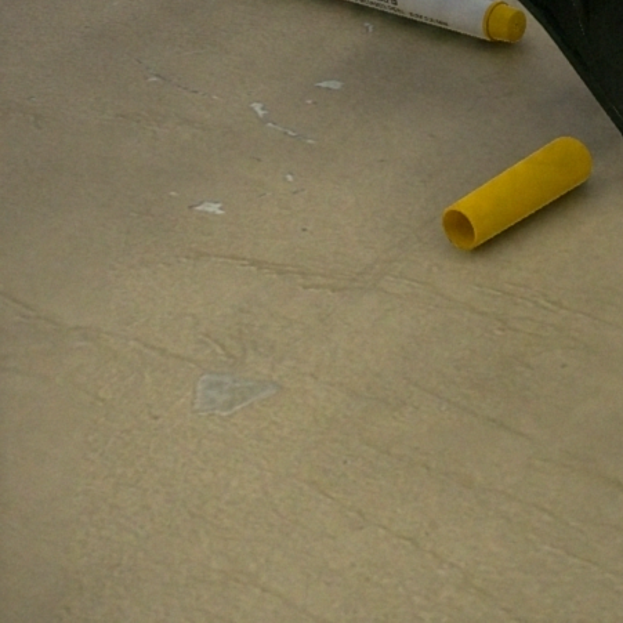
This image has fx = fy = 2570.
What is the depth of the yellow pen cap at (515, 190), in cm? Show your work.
Physical size ≈ 1.1 cm
Opposite edges: (504, 172), (530, 213)
Size in pixels = √((530 - 504)² + (213 - 172)²) = 49 px
Distance from the camera = focal length · physical size / size in pixels = 2570 · 1.1 / 49 = 57.7 cm
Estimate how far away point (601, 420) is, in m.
0.52
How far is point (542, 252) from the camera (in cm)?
58.6
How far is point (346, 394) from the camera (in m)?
0.54
